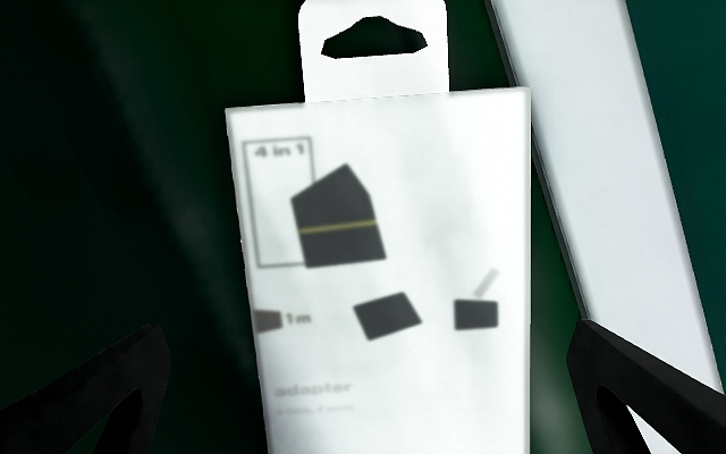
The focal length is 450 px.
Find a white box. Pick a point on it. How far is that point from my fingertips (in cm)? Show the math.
Where the fingertips would meet: pixel (367, 340), depth ≈ 11.0 cm
White box: pixel (376, 188), depth ≈ 14.4 cm
Forward = object depth − fingertip depth = 14.4 − 11.0 = 3.4 cm
Right of the fingertips ≈ 0.3 cm
Down from the fingertips ≈ -4.0 cm
Distance = √(forward² + right² + down²) = √(3.4² + 0.3² + (-4.0)²) = 5.3 cm
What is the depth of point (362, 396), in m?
0.158
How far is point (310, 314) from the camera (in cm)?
15.2
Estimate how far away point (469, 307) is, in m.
0.152
